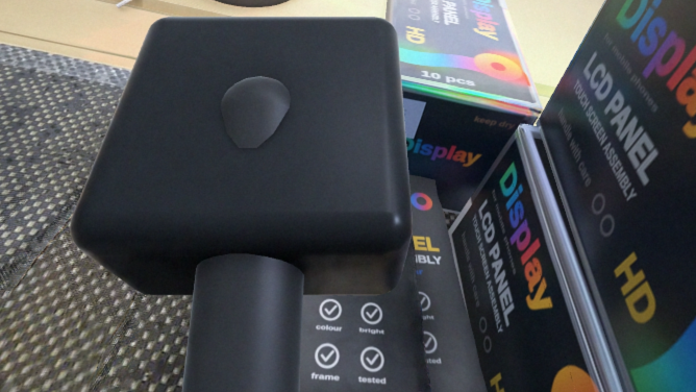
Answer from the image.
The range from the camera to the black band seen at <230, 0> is 0.465m.
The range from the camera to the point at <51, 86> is 0.332m.
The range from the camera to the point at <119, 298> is 0.237m.
